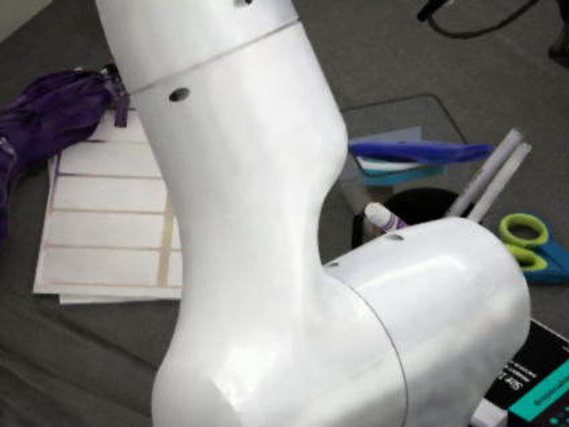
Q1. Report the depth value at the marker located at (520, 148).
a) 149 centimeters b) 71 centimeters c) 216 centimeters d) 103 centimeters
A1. c

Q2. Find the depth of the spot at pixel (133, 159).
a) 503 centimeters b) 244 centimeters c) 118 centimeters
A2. b

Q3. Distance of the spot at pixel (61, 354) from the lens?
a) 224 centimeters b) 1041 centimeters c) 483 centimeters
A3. a

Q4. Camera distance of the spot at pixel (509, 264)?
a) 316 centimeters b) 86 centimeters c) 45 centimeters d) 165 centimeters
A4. d

